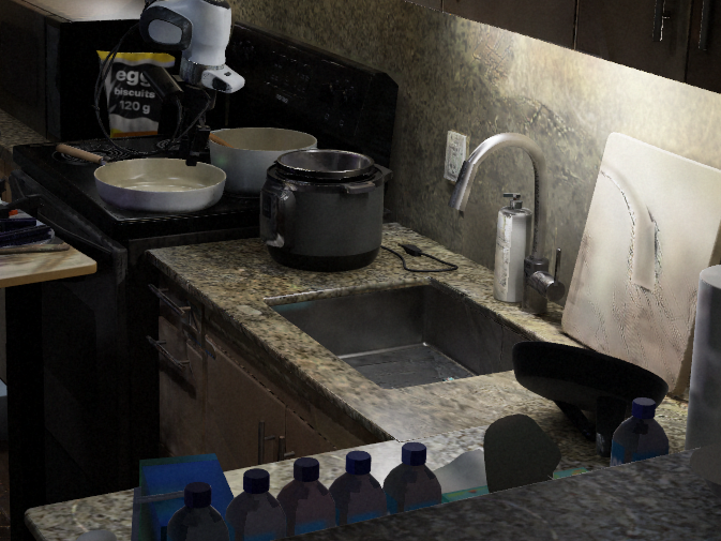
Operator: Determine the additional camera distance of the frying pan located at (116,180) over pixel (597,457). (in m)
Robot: about 1.16 metres
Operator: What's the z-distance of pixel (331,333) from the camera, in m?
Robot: about 3.13 metres
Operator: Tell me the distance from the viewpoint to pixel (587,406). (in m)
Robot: about 2.45 metres
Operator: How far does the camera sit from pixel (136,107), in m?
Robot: about 4.09 metres
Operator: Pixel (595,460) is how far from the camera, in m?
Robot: about 2.35 metres
